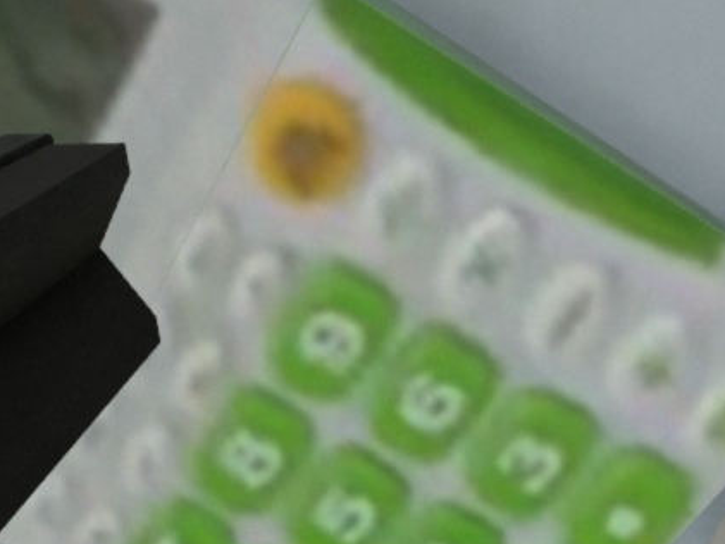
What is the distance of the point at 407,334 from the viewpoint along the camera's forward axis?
0.15 m

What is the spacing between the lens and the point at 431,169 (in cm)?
14.2

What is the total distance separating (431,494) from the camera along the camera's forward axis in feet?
0.51

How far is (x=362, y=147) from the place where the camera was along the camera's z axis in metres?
0.14

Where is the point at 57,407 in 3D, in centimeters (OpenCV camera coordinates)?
(-2.5, 1.2, 8.7)

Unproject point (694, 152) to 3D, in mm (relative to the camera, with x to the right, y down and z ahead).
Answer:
(51, -18, 149)

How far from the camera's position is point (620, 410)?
0.472 feet

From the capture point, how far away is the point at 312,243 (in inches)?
5.89

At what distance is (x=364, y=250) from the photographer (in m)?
0.15

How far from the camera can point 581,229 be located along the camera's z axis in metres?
0.14

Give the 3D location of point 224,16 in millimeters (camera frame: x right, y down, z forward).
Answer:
(-18, -34, 142)

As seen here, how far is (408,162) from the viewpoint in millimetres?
143
